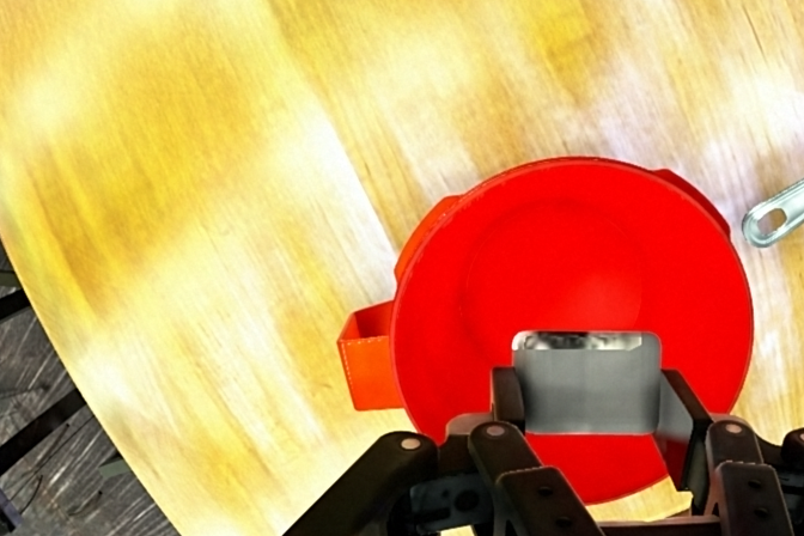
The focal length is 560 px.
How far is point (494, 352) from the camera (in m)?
0.283
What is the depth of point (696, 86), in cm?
23.6
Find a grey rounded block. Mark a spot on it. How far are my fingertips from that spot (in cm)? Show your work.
Where the fingertips would meet: pixel (583, 393), depth: about 17.1 cm
Grey rounded block: pixel (623, 363), depth: about 15.5 cm
Forward = object depth - fingertip depth = 15.5 - 17.1 = -1.6 cm
Right of the fingertips: about 0.9 cm
Down from the fingertips: about -1.0 cm
Straight-line distance = sqrt(forward^2 + right^2 + down^2) = sqrt((-1.6)^2 + 0.9^2 + (-1.0)^2) = 2.1 cm
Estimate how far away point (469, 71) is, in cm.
23.7
